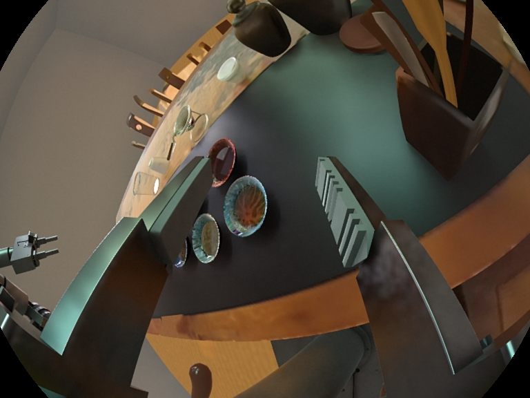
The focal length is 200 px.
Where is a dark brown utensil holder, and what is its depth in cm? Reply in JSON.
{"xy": [450, 127], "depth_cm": 7.9}
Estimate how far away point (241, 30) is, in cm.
25.0
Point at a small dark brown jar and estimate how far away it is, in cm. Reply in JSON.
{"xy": [267, 37], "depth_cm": 25.8}
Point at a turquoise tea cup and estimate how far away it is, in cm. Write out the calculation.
Location: (212, 247)
Endpoints: (207, 213), (207, 263)
Apparent size = 263 - 213 = 50 px
Physical size ≈ 8.4 cm
Distance from the camera = focal length · physical size / apparent size = 200 · 8.4 / 50 = 33.6 cm
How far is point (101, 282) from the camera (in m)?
0.023
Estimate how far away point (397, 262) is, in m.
0.028
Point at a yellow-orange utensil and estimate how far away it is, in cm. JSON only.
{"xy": [439, 54], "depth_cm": 7.3}
